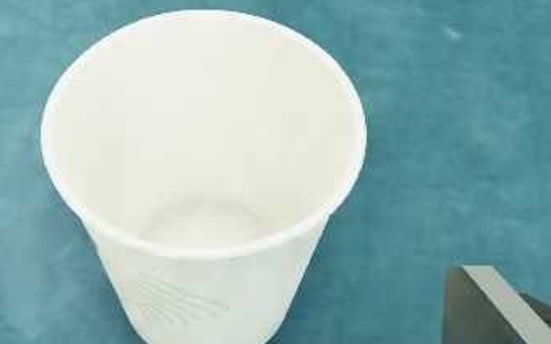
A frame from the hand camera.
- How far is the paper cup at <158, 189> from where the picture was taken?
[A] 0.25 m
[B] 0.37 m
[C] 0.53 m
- [A]
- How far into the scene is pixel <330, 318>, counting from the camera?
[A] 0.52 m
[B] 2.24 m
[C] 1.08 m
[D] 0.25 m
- [D]
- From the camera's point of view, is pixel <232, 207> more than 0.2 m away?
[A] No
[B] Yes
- [B]
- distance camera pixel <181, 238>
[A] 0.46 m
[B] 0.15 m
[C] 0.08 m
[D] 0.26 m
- [D]
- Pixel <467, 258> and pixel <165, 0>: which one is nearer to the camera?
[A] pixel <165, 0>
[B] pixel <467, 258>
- [B]
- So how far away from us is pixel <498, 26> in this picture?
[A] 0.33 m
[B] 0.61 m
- [A]
